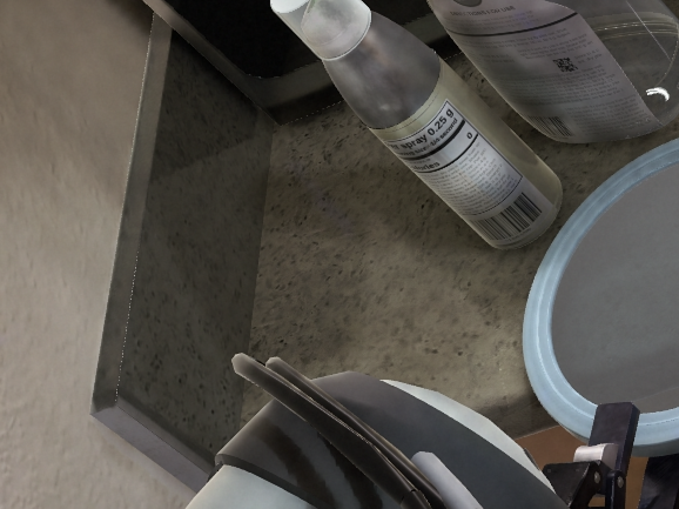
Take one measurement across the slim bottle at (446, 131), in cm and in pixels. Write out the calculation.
Real span ≈ 5.3 cm
Opposite edges: (410, 169), (480, 97)
Span in pixels = √((480 - 410)² + (169 - 97)²) = 100 px
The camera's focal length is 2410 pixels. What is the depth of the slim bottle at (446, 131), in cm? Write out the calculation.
Depth = focal length · real span / span in pixels = 2410 · 5.3 / 100 = 127.7 cm
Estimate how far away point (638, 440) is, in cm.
117.1
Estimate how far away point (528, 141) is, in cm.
135.8
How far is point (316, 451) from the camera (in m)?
0.588
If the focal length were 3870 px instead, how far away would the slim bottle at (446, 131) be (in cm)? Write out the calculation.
Depth = focal length · real span / span in pixels = 3870 · 5.3 / 100 = 205.1 cm
